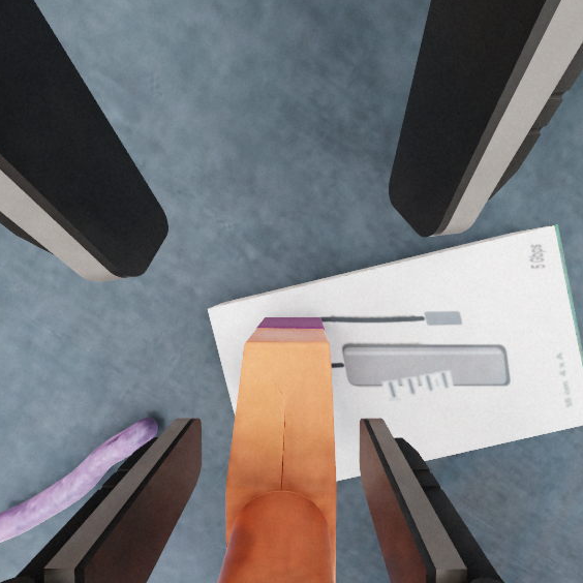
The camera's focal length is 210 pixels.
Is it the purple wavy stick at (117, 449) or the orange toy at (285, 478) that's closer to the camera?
It looks like the orange toy is nearer.
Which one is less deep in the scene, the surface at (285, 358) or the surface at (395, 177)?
the surface at (395, 177)
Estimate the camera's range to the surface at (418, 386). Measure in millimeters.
About 114mm from the camera.
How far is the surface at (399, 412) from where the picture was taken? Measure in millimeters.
Looks like 116mm.
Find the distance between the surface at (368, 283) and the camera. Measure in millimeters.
Around 109mm.
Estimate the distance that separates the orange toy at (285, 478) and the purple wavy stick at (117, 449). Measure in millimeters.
They're about 132mm apart.
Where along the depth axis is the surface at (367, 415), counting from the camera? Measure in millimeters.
118mm from the camera.
